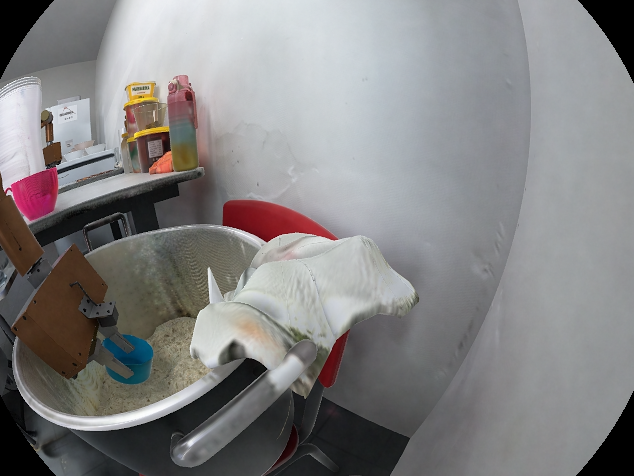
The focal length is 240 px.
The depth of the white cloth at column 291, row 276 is 14.0 centimeters.
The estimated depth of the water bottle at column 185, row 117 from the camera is 45.2 centimeters.
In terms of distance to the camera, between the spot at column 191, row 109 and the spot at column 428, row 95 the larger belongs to the spot at column 191, row 109.
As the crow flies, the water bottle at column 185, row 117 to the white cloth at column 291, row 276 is 51.6 centimeters.
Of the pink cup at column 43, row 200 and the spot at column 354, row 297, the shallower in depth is the spot at column 354, row 297.
